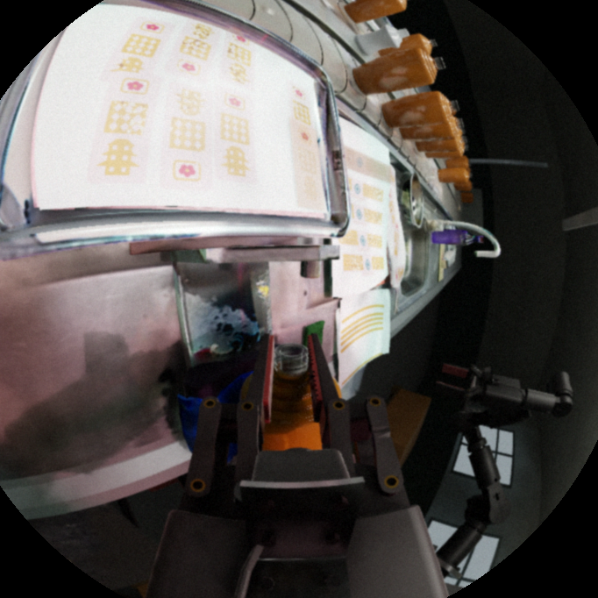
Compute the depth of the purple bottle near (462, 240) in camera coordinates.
It's about 83.8 centimeters away.

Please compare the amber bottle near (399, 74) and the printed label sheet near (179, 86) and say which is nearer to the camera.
I'd say the printed label sheet.

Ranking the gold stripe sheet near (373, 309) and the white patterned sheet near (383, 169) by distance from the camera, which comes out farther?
The gold stripe sheet lies farther out.

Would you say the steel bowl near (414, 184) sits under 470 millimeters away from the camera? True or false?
False

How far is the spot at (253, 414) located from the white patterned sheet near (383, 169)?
Around 49.4 centimeters.

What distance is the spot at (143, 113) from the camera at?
I'd say 10.1 centimeters.

